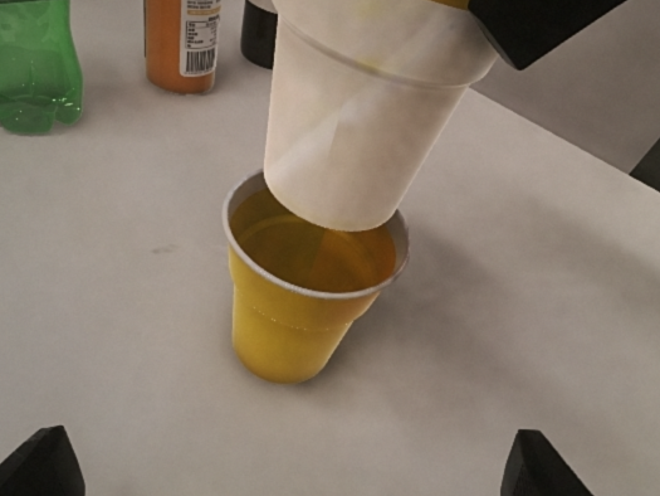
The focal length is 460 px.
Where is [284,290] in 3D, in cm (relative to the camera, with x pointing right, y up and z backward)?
(-1.5, -1.4, -15.3)

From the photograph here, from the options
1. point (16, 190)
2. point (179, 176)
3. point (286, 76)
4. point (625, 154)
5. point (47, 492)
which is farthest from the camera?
point (625, 154)

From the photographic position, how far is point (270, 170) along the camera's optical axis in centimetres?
14.2

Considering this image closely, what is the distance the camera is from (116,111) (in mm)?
326

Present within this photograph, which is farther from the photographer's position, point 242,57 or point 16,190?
point 242,57

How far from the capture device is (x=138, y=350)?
20.9 cm

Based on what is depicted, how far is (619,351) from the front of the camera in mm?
286

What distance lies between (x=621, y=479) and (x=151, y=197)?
28.9 cm

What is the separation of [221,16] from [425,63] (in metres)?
0.461

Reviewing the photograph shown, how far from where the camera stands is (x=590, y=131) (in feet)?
1.604

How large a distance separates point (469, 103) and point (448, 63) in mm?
432

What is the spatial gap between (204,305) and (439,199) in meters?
0.200

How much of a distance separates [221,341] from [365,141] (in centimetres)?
14.0

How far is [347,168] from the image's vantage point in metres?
0.124

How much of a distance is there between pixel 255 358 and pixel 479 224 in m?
0.212

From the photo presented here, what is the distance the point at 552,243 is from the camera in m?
0.350

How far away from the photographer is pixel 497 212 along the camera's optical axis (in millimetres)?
361

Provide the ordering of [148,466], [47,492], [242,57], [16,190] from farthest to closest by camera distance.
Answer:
[242,57] → [16,190] → [148,466] → [47,492]

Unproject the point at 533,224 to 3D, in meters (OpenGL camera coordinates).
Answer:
(0.160, 0.019, -0.362)

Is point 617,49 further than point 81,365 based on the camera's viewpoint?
Yes

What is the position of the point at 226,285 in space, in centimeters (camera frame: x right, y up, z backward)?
(-5.4, -1.9, -24.6)

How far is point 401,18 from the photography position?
0.091 meters
